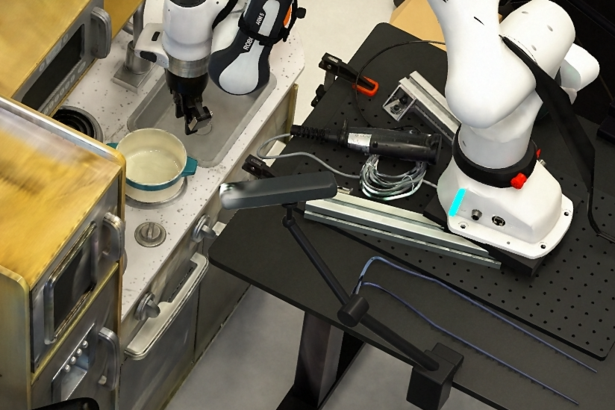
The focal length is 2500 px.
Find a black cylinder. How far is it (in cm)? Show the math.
Position in the image: (392, 143)
Edges: (292, 124), (440, 150)
Size in pixels = √((440 - 292)² + (150 - 124)²) = 150 px
Actual size ≈ 25.6 cm
Distance from the camera = focal length × actual size / size in pixels = 2500 × 25.6 / 150 = 426.7 cm
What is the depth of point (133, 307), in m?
4.24
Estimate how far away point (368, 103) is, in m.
4.25
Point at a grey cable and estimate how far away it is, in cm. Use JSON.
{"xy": [375, 191], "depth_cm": 410.5}
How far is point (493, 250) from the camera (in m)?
4.03
